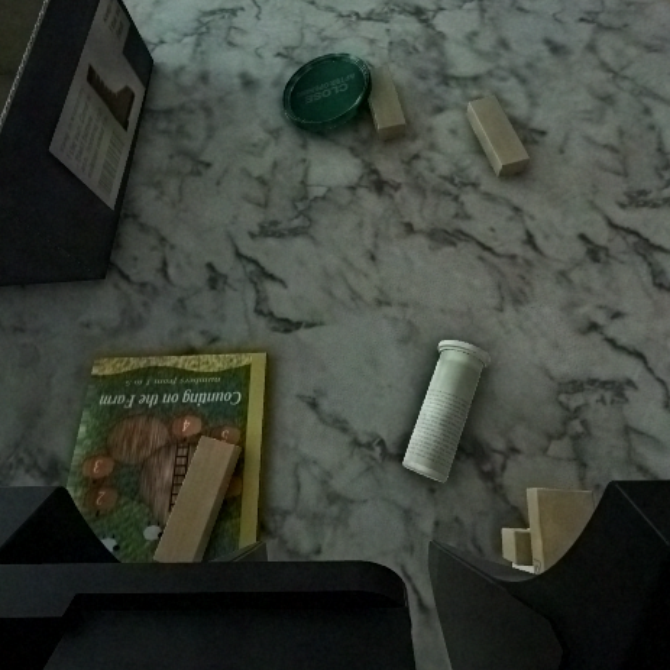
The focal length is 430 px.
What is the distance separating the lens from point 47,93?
306mm

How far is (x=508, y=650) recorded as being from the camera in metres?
0.080

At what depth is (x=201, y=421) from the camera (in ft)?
0.987

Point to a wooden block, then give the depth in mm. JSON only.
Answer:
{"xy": [196, 510], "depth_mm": 265}

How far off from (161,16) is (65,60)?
219 mm

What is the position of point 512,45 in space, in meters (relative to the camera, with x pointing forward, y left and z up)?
(0.405, -0.173, 0.280)

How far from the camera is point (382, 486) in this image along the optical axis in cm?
28.0

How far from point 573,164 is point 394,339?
8.51 inches

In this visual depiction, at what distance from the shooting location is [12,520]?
1.87 inches

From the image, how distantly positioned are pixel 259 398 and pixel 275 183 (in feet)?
0.641

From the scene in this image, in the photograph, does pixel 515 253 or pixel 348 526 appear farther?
pixel 515 253

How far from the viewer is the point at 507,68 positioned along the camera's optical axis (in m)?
0.396

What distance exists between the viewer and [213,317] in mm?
339

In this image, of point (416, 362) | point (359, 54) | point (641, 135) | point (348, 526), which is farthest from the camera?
point (359, 54)

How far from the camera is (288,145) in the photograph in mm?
394

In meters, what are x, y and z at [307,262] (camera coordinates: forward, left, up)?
(0.347, 0.022, 0.059)

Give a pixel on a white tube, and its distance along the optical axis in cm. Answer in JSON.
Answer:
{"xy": [431, 452], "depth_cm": 25.6}

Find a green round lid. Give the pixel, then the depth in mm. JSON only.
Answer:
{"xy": [343, 80], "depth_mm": 394}

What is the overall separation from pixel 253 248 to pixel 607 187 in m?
0.292

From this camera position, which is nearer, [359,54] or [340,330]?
[340,330]
